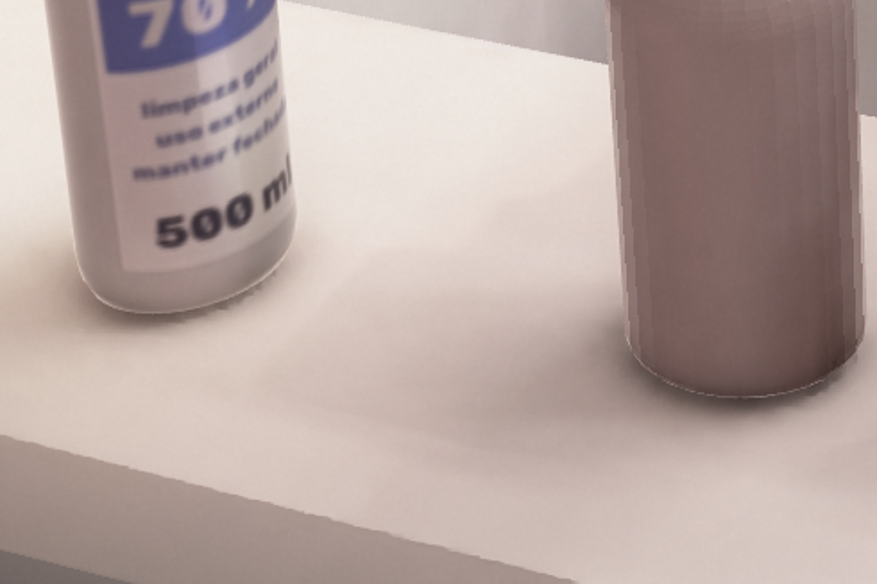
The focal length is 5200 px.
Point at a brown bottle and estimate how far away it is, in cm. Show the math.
Position in the image: (711, 85)
Endpoints: (614, 142), (860, 133)
Apparent size = √((860 − 614)² + (142 − 133)²) = 246 px
Actual size ≈ 6.7 cm
Distance = focal length × actual size / apparent size = 5200 × 6.7 / 246 = 141.6 cm
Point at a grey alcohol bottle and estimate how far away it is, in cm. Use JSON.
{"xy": [194, 43], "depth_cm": 144.4}
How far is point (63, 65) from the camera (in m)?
1.450
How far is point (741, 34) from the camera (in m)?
1.370
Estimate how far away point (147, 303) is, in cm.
148.1
